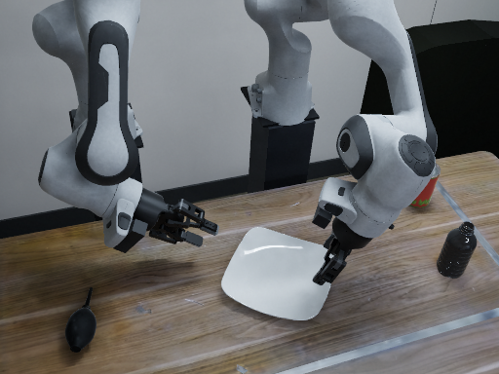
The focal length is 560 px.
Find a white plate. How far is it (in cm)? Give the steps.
Position in the image: (270, 256)
Edge pixels: (231, 260), (329, 290)
Apparent size = √((329 − 231)² + (290 − 260)²) = 102 px
Actual size ≈ 21.0 cm
Depth = focal length × actual size ÷ apparent size = 560 × 21.0 ÷ 102 = 115.3 cm
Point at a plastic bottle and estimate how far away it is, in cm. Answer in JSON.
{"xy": [446, 261], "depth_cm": 115.2}
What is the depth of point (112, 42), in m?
0.87
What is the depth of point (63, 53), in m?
1.20
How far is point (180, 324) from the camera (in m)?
1.07
